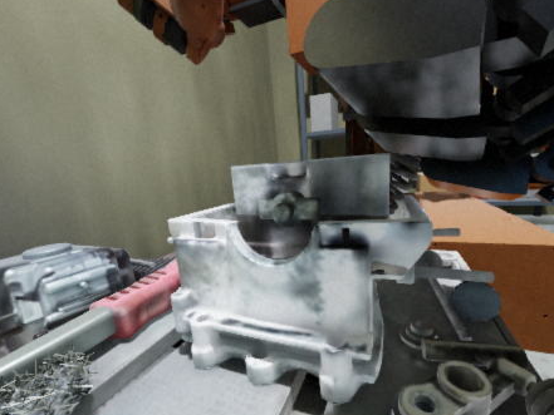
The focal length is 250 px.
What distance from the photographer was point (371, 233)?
0.099 meters

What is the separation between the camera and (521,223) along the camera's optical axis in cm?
39.0

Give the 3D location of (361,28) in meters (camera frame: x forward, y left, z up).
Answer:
(0.054, -0.018, 0.036)

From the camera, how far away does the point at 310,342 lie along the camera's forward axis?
100 mm

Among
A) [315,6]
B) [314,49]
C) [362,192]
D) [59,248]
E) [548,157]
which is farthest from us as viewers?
[59,248]

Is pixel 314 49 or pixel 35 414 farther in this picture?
pixel 35 414

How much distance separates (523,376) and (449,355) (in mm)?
27

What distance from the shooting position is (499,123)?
71mm

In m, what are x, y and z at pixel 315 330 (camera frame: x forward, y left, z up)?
(0.106, -0.018, -0.055)

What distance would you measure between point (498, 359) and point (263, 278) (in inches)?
3.96

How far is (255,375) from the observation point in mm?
108

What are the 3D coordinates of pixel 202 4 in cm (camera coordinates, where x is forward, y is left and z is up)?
(35.8, 9.0, 25.8)

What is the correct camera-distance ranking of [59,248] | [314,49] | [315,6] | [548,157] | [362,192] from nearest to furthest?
[314,49] < [548,157] < [362,192] < [315,6] < [59,248]

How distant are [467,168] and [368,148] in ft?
2.439

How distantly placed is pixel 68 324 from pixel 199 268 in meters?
0.078

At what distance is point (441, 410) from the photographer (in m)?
0.070

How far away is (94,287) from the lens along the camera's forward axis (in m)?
0.658

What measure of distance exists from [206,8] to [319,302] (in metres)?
0.412

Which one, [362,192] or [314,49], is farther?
[362,192]

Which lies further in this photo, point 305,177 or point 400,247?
point 305,177

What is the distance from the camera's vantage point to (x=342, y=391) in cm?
9.4

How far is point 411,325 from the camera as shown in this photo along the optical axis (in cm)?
12.7
